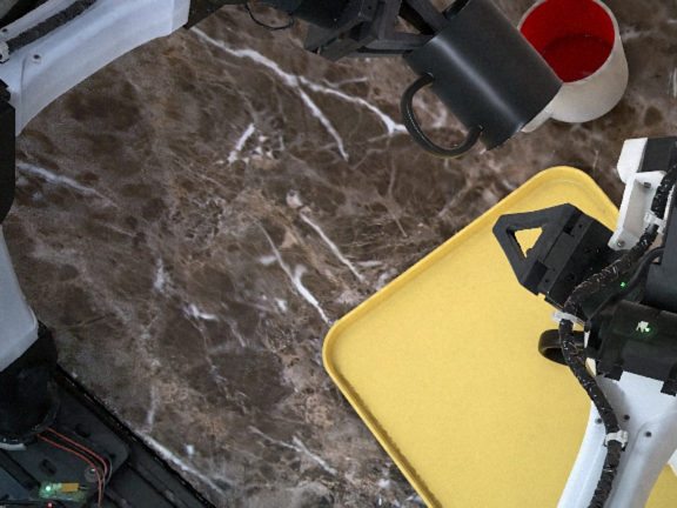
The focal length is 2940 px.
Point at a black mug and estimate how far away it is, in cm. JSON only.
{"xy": [487, 87], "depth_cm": 223.7}
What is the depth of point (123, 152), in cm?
250.0
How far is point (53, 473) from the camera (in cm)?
239.5
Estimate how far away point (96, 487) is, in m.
2.38
